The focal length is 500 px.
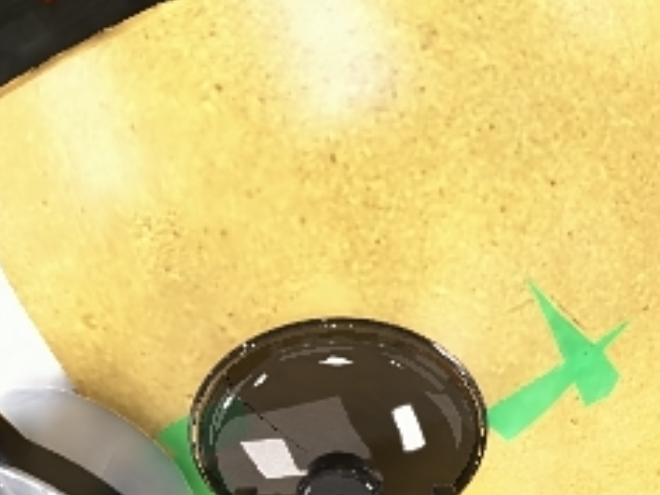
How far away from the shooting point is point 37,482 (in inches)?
5.34

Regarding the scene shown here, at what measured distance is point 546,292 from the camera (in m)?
0.178

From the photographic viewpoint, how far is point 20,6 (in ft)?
2.591

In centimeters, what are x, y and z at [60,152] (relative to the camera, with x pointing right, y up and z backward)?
(-10.0, 3.4, -16.3)

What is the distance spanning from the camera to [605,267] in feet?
0.576

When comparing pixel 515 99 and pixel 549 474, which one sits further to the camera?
pixel 549 474

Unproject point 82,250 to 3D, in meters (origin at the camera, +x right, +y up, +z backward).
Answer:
(-0.094, -0.002, -0.174)

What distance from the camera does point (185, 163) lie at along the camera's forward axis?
0.165 metres

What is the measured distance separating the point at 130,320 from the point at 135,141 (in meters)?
0.069

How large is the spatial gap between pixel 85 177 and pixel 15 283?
0.196 feet

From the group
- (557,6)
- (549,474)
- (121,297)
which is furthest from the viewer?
(549,474)

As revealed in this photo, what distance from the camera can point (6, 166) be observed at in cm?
16.4

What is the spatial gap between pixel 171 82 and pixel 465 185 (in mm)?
106

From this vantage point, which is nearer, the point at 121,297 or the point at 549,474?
the point at 121,297

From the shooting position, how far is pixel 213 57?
154 millimetres

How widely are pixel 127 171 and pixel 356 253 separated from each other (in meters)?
0.086

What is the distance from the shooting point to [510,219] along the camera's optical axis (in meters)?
0.170
